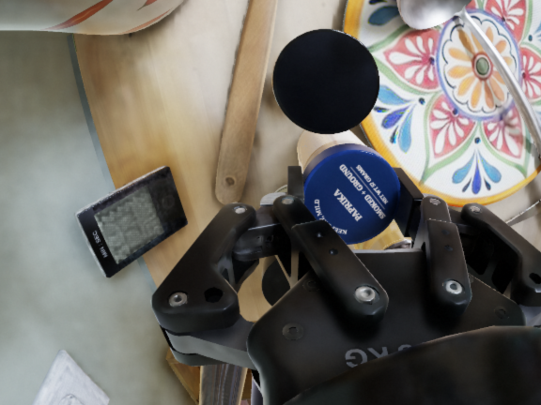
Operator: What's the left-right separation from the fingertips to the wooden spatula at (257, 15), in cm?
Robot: 5.3 centimetres left
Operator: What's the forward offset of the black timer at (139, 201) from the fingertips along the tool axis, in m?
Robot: roughly 0.043 metres
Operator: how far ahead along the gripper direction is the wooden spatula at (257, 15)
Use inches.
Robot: roughly 3.5 inches
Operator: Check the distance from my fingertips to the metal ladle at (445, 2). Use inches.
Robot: roughly 7.3 inches
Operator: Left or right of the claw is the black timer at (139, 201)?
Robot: left
